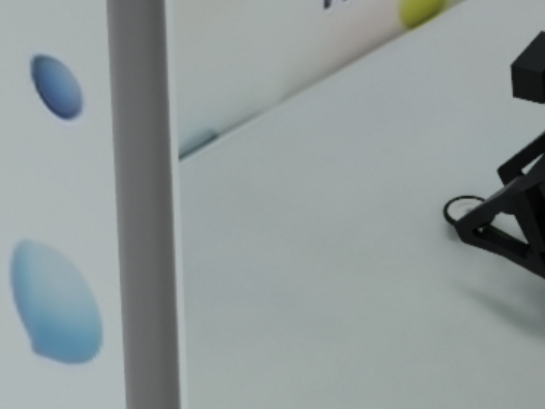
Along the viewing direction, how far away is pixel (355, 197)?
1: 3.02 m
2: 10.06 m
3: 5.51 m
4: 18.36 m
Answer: 1: 3.02 m
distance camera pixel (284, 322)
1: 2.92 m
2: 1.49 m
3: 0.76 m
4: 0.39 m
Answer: 1: 2.92 m
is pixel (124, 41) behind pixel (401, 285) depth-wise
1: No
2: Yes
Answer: 1: No
